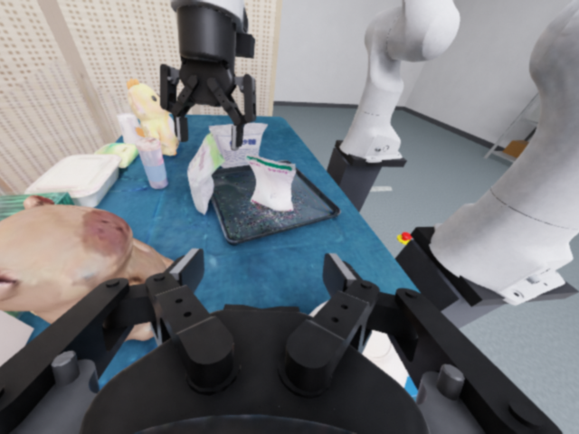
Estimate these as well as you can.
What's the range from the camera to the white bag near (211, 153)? 408 millimeters
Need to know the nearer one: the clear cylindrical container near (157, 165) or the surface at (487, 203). The surface at (487, 203)
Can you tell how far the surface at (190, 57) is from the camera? 251 millimeters
